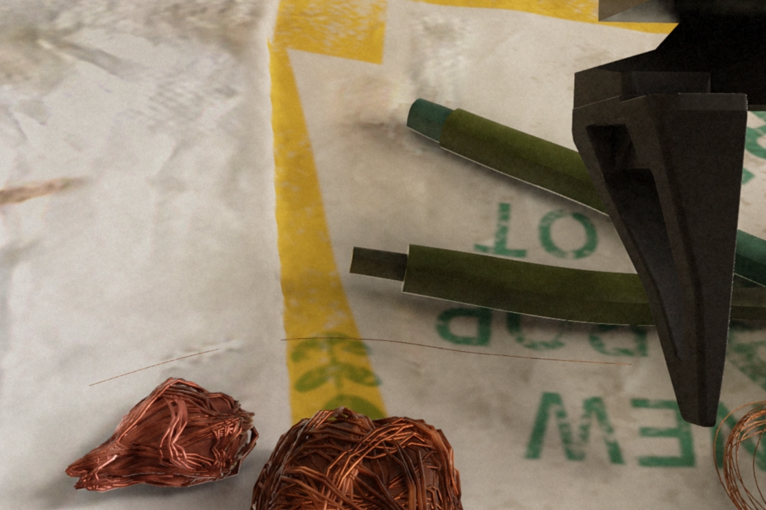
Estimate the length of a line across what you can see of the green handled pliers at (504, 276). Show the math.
True size ~ 1.4 cm
Endpoints: (500, 310), (507, 258)
Apparent size = sqrt((507 - 500)**2 + (310 - 258)**2) = 52 px
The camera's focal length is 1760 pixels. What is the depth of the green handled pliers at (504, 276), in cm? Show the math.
Depth = focal length * true size / apparent size = 1760 * 1.4 / 52 = 47.4 cm
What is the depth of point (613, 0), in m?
0.419
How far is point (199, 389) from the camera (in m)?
0.405
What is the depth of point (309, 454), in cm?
36.8
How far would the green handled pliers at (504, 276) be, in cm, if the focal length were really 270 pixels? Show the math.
Depth = focal length * true size / apparent size = 270 * 1.4 / 52 = 7.3 cm
